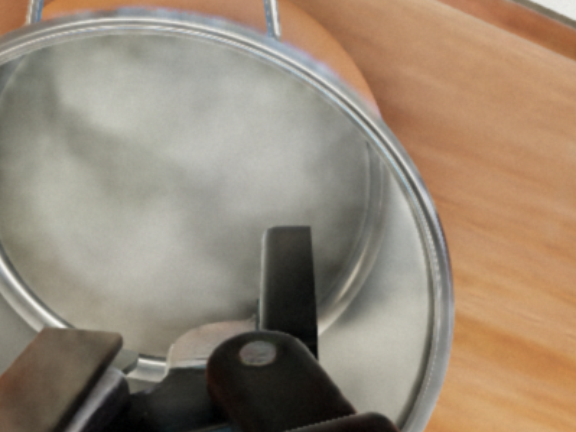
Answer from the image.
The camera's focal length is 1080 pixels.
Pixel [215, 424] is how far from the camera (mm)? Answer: 120 millimeters
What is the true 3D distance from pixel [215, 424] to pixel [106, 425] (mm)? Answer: 13 millimeters
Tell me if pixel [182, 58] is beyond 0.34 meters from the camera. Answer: No
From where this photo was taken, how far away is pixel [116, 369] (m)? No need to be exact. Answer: 0.12 meters
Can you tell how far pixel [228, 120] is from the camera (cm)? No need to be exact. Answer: 22 centimeters
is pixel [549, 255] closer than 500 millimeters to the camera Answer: Yes
